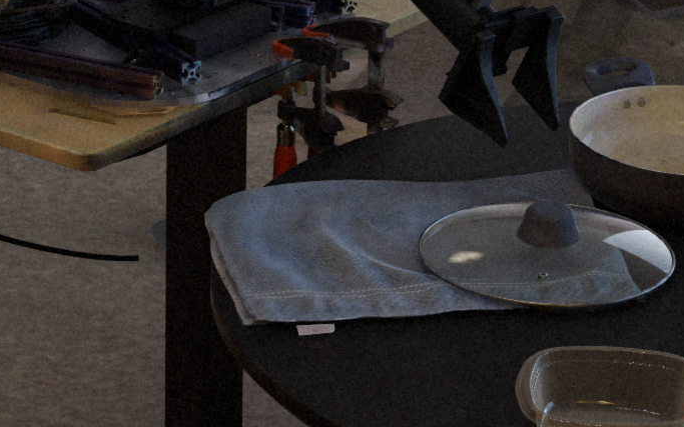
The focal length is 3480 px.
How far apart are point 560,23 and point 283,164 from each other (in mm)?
500

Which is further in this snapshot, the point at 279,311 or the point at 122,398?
the point at 122,398

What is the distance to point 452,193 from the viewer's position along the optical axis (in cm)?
377.6

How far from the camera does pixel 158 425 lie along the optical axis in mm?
4903

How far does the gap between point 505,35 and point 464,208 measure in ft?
0.712

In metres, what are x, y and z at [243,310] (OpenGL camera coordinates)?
(-0.098, -0.097, -3.488)

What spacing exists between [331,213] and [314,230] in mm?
68

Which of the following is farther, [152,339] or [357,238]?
[152,339]

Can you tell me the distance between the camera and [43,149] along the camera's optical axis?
3.728 m

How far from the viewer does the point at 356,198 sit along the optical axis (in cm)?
375.3

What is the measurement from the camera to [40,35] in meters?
3.976

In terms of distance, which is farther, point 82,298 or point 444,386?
point 82,298

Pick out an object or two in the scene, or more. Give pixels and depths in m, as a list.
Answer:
- cookware (620, 132): 3.906 m
- lid (521, 266): 3.549 m
- clear plastic container (617, 413): 3.306 m
- towel (365, 259): 3.593 m

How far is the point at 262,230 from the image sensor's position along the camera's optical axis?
3.655 metres

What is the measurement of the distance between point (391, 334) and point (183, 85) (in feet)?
1.765

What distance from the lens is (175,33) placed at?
393.2 centimetres

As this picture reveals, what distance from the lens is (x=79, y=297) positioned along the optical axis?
5295 mm

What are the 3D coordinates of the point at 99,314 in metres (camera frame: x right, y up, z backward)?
(-0.365, -0.152, -5.241)
